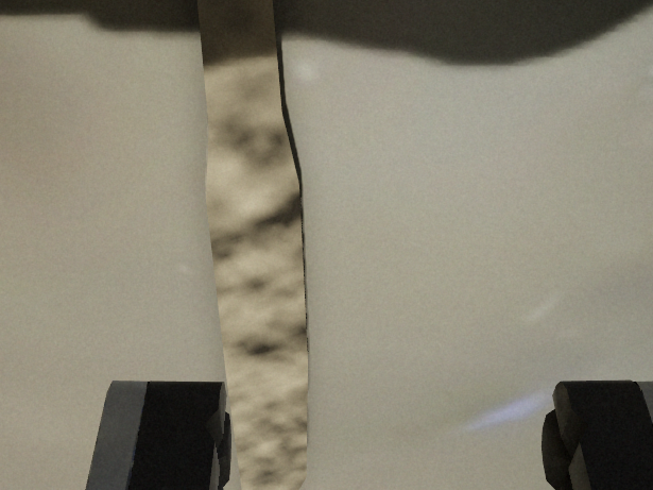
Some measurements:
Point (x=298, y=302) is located 148 millimeters from the end effector's fingertips.
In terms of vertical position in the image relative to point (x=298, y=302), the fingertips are further down.
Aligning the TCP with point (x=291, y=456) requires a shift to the left.
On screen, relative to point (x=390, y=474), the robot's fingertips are higher.
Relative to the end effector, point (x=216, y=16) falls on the left.
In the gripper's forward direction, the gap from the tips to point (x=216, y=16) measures 94 millimeters.
